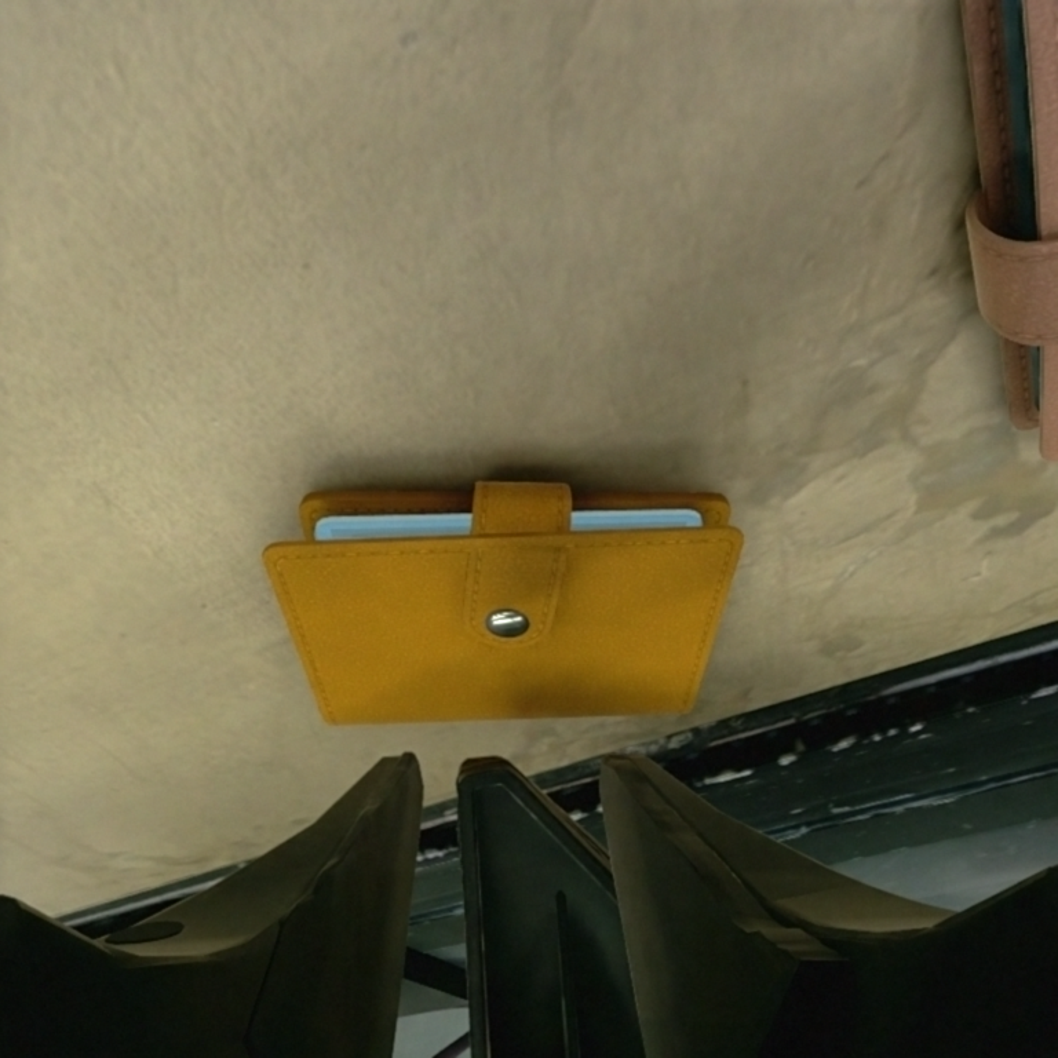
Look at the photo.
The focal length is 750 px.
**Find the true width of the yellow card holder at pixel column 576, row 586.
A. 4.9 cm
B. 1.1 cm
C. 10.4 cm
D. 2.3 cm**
C. 10.4 cm

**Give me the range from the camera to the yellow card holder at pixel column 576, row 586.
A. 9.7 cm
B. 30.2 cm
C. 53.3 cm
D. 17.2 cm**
D. 17.2 cm

